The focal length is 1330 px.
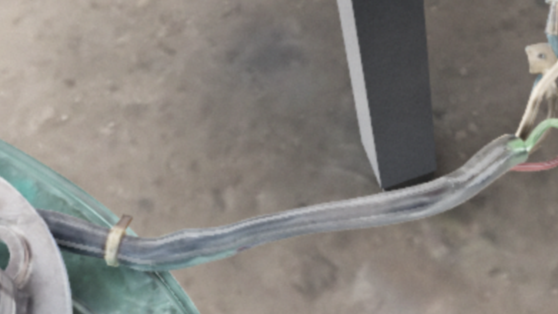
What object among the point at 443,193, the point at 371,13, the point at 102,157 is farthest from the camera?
the point at 102,157

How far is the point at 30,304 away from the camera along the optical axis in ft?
1.41

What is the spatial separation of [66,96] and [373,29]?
34.9 centimetres

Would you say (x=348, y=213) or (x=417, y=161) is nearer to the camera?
(x=348, y=213)

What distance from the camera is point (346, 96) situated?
3.305 ft

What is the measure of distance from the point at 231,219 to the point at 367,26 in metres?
0.25

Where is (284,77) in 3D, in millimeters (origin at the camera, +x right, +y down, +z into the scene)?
(4, -61, 1023)

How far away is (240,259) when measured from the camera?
0.95m

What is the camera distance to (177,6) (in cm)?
107.0

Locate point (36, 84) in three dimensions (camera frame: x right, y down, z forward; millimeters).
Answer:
(-191, -57, 1053)

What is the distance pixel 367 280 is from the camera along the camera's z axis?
3.061 feet

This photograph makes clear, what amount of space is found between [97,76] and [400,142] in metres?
0.28

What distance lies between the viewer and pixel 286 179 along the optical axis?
3.218ft

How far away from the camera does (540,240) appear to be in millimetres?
929

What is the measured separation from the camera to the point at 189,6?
1.07 metres

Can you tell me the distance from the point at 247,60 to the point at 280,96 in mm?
43

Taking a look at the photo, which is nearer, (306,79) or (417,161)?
(417,161)

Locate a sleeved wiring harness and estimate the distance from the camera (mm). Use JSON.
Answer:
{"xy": [338, 217], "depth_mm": 440}
